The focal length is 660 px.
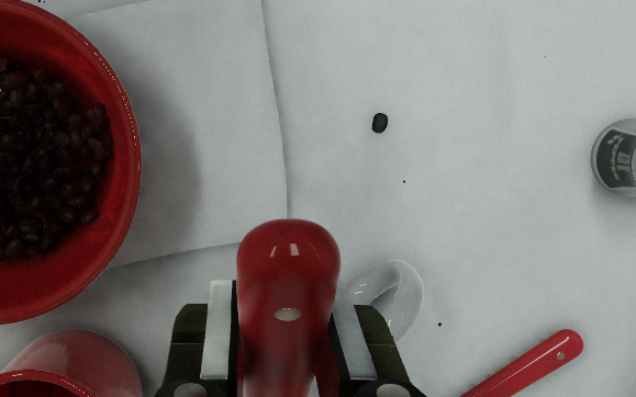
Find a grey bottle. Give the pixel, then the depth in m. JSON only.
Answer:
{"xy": [635, 165], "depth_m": 0.353}

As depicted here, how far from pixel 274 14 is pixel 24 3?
0.441 ft

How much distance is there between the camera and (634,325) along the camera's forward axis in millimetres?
410

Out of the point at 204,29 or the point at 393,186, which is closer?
the point at 204,29

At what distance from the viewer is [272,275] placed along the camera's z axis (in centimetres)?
10.5

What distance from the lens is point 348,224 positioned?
1.270ft

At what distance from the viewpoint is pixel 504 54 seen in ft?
1.251

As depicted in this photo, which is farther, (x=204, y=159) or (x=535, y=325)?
(x=535, y=325)

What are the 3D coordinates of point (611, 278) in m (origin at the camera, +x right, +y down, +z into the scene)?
(0.167, 0.045, 0.405)

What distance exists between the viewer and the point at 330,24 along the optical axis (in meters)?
0.370

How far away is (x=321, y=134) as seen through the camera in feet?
1.242

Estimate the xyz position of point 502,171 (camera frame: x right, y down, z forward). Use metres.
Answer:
(0.104, -0.016, 0.390)

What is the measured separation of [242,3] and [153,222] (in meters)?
0.133

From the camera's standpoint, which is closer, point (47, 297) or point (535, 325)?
point (47, 297)

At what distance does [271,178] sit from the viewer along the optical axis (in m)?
0.375

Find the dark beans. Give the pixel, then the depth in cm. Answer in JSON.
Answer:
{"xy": [10, 136], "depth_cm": 33.8}

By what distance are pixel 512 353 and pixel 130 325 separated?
0.736 ft

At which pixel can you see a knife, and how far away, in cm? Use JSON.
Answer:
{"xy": [307, 271], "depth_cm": 10.5}

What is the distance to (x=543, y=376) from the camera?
0.400 metres

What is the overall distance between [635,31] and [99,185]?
312 millimetres
